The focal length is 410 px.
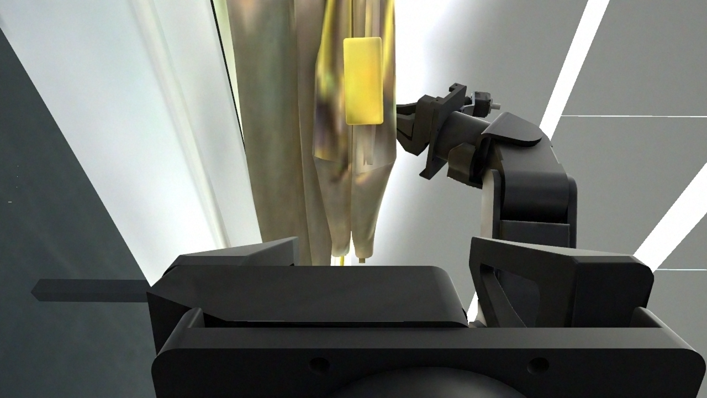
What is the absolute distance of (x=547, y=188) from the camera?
37.1cm

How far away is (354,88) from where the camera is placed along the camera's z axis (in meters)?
0.248

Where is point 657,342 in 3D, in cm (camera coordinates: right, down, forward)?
(5.6, 2.6, 7.4)

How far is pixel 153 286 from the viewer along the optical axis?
0.300 feet

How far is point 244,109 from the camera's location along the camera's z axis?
352 mm

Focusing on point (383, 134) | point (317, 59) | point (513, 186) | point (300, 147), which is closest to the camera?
point (383, 134)

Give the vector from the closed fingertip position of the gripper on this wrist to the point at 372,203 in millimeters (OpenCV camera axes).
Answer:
(3, -19, 168)

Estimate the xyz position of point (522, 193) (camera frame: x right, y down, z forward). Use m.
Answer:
(0.155, -0.005, 0.372)

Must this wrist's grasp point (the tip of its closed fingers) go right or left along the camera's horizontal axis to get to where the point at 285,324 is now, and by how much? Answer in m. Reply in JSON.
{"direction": "left", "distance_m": 0.028}

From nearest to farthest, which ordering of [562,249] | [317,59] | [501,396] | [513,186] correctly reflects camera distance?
1. [501,396]
2. [562,249]
3. [317,59]
4. [513,186]

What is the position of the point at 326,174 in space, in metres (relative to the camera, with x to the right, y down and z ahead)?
(-0.023, -0.020, 0.344)

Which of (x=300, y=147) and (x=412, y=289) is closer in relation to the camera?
(x=412, y=289)

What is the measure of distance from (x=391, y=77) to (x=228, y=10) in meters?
0.133

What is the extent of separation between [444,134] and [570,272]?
363mm

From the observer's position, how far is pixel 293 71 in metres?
0.329

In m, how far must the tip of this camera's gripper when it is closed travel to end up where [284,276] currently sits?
0.089

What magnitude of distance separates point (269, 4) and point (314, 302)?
10.45 inches

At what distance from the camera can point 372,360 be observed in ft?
0.242

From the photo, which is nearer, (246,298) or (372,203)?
(246,298)

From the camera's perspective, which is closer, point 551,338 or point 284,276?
point 551,338

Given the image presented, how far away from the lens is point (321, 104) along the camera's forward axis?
1.078ft

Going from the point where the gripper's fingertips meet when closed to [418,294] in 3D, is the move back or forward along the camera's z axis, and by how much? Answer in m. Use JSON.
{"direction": "back", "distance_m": 0.092}

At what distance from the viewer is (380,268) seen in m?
0.097

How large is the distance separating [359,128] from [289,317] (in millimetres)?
209

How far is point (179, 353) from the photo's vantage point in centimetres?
7.3

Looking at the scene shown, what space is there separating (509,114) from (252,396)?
430mm

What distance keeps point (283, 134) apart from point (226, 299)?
0.286 meters
